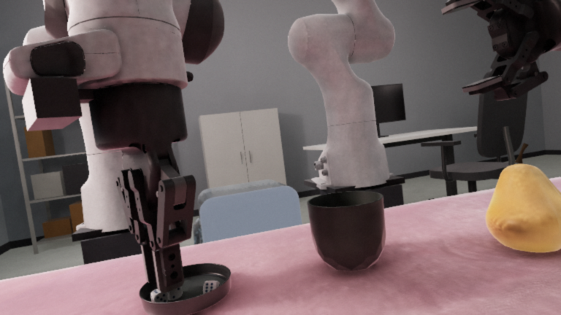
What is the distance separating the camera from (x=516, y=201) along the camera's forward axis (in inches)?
12.50

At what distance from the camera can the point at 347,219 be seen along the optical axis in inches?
11.95

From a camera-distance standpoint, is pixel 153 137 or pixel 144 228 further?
pixel 144 228

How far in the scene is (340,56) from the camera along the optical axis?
2.332ft

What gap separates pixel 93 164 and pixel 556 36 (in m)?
0.710

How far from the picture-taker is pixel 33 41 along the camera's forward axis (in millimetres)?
577

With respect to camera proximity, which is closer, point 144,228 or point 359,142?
point 144,228

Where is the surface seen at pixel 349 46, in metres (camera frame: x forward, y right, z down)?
(0.723, 0.148, -0.239)

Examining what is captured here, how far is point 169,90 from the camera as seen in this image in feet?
0.904

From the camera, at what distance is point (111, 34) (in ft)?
0.800

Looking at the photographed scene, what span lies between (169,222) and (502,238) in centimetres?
30.8

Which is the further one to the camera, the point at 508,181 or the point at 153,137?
the point at 508,181

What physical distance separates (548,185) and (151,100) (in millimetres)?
360

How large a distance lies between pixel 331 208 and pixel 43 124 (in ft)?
0.783

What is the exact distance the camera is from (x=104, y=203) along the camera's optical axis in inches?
23.82

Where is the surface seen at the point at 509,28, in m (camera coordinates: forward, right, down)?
(0.383, 0.261, -0.148)

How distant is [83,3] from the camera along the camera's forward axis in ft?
0.818

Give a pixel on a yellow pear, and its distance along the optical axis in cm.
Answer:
(514, 214), 31.3 cm

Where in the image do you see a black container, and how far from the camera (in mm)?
(353, 230), 304 mm
